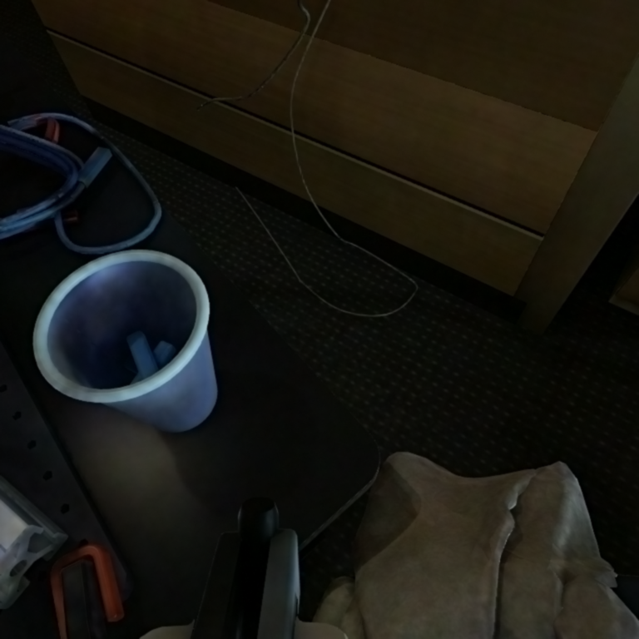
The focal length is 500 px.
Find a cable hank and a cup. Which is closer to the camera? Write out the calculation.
Cable hank: at (12, 135), depth ≈ 41.8 cm
Cup: at (89, 313), depth ≈ 28.2 cm
Comparison: 28.2 < 41.8
Closer to the camera: cup
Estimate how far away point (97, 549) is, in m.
0.28
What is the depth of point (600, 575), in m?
0.29
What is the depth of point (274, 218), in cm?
136.7
